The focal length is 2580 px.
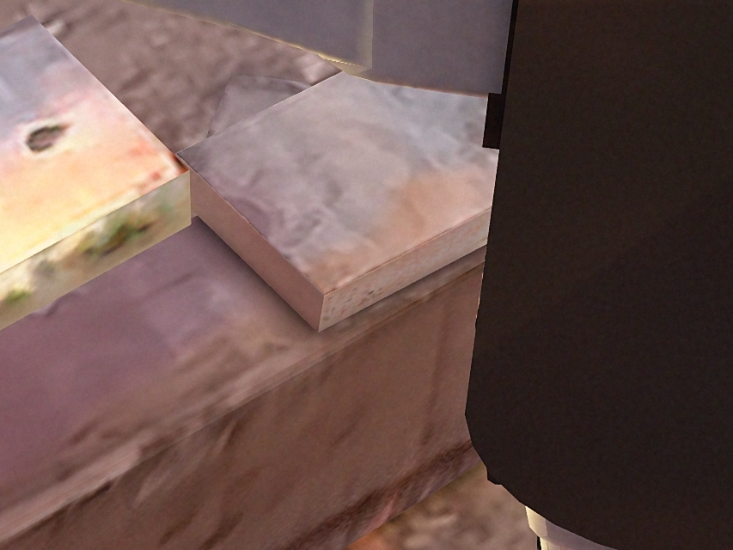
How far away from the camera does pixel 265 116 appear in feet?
2.26

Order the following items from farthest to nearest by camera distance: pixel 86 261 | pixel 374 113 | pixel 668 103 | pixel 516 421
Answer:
1. pixel 374 113
2. pixel 86 261
3. pixel 516 421
4. pixel 668 103

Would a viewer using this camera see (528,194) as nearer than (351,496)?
Yes

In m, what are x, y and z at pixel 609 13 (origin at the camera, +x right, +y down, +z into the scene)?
(0.025, -0.027, 0.266)

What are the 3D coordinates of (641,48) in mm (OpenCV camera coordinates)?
(29, -24, 269)

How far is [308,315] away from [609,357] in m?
0.36

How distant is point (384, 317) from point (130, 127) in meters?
0.11

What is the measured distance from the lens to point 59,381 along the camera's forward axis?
65.3cm

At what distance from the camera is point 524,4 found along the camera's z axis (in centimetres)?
26.6

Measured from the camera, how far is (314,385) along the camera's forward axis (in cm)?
67.4

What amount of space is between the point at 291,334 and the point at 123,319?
0.04m

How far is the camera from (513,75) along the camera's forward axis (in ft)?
0.90

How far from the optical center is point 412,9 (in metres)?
0.29

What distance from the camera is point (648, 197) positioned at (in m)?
0.29

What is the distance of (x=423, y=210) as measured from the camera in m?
0.68

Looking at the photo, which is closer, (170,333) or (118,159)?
(118,159)

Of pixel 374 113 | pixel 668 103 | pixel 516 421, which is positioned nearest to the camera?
pixel 668 103

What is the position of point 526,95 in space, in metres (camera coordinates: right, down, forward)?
(0.017, -0.019, 0.277)

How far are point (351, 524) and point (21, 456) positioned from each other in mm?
138

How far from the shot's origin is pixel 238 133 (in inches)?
26.95

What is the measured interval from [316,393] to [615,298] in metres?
0.38

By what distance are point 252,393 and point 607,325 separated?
0.35 m

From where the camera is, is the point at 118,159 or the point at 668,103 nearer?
the point at 668,103
